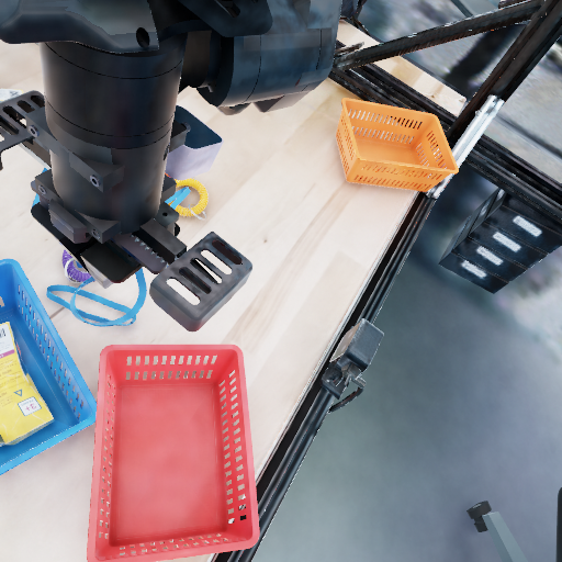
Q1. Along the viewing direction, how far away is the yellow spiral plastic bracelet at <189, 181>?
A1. 0.537 m

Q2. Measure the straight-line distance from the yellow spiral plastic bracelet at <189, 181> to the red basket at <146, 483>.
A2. 0.320 m

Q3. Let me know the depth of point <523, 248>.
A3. 0.752 m

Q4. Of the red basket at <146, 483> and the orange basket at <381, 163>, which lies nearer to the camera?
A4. the red basket

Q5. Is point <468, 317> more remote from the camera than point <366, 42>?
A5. yep

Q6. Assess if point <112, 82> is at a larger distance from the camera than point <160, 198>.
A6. nope

